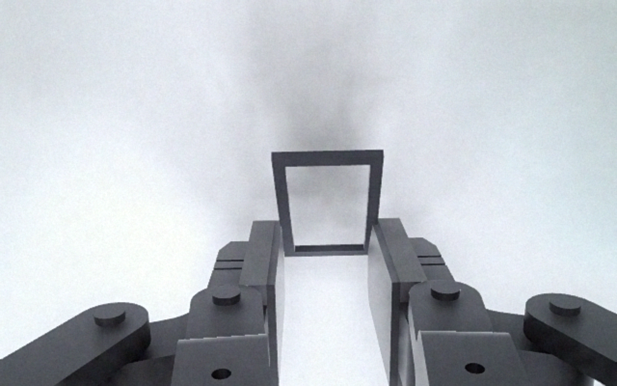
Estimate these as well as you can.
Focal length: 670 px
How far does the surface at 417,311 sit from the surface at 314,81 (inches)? The distance separating the surface at 314,81 and the surface at 417,311 is roughly 3.1 inches.
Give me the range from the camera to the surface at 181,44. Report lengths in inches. Looking through the camera, the surface at 181,44 is about 6.5 inches away.
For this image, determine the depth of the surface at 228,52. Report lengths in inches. The camera sees the surface at 228,52 at a depth of 6.5 inches.
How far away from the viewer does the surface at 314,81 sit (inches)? Measured from the camera, the surface at 314,81 is 6.6 inches away.
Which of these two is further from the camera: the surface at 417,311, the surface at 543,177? As for the surface at 417,311 and the surface at 543,177, the farther away is the surface at 543,177.
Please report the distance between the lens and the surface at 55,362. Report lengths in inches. In this image, the depth of the surface at 55,362 is roughly 3.7 inches.
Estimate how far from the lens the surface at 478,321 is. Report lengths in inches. The camera sees the surface at 478,321 at a depth of 4.1 inches.
